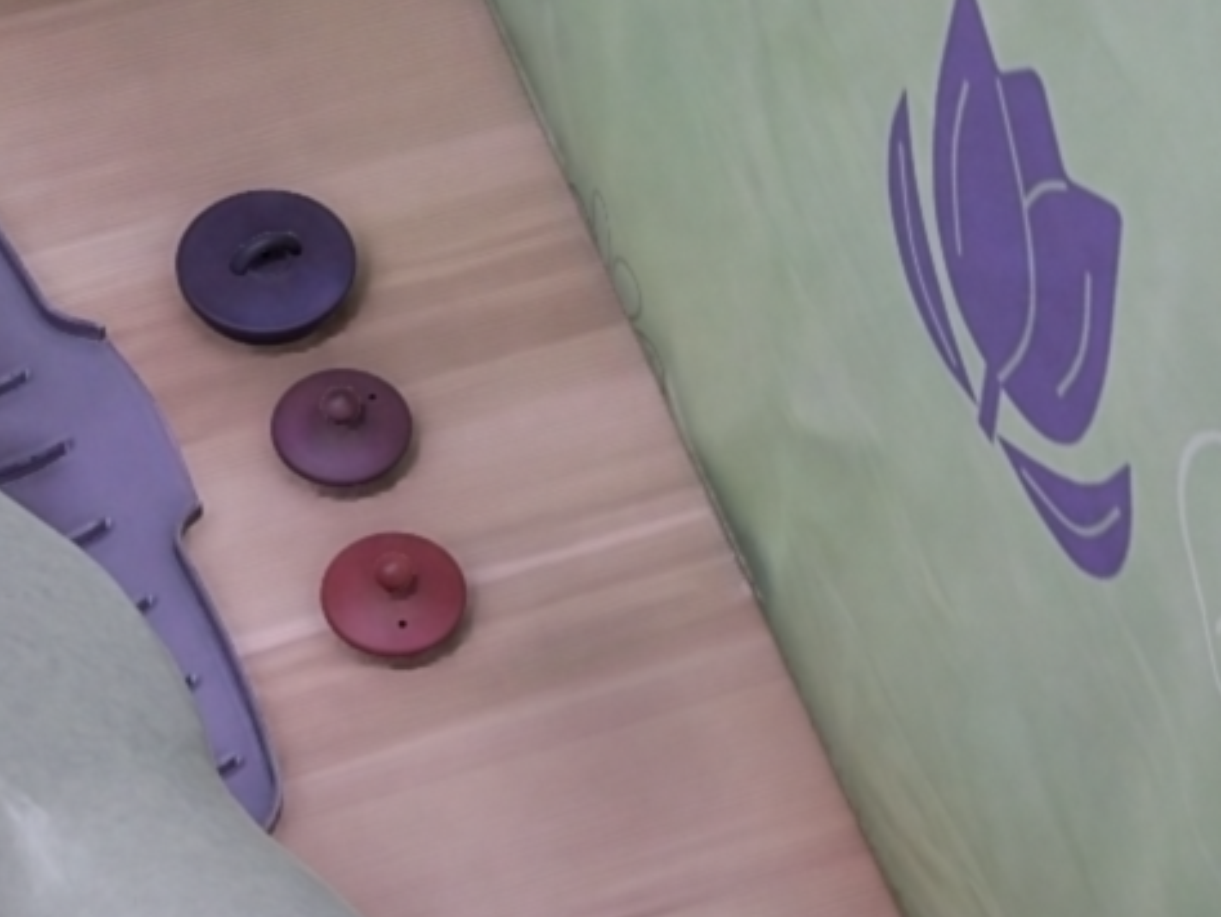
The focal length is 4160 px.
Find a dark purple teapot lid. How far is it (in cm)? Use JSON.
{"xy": [279, 292], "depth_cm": 136.0}
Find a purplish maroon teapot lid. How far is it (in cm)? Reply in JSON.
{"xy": [349, 441], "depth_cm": 132.7}
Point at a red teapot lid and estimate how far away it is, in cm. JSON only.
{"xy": [387, 578], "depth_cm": 128.6}
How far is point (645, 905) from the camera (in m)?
1.250
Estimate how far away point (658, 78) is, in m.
1.265
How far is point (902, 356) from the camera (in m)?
1.113
